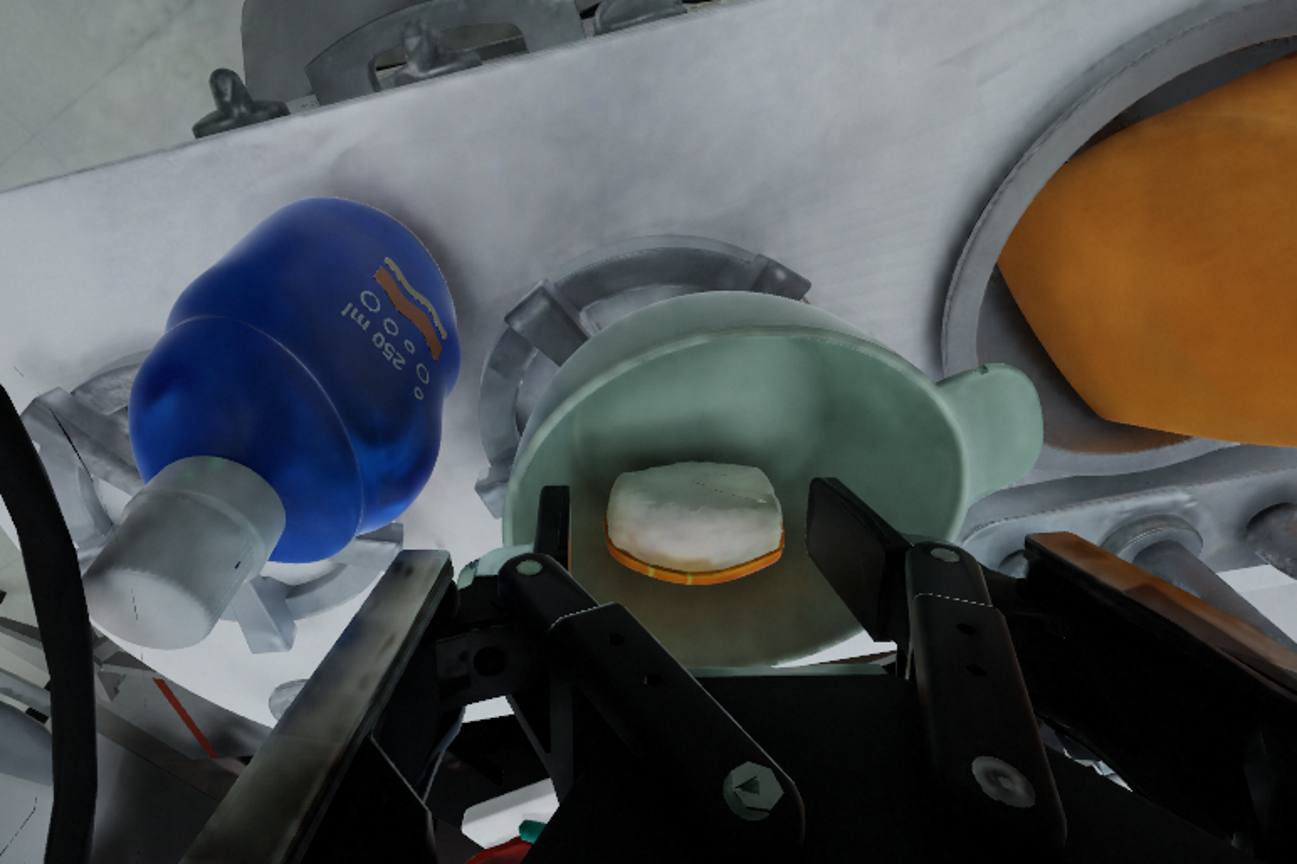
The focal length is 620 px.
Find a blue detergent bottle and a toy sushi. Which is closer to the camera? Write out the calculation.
Blue detergent bottle: pixel (321, 353), depth ≈ 13.4 cm
Toy sushi: pixel (741, 533), depth ≈ 18.4 cm
Compare the depths: 13.4 < 18.4
Answer: blue detergent bottle
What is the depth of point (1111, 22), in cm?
17.7
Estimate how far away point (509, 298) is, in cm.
21.3
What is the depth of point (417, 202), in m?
0.20
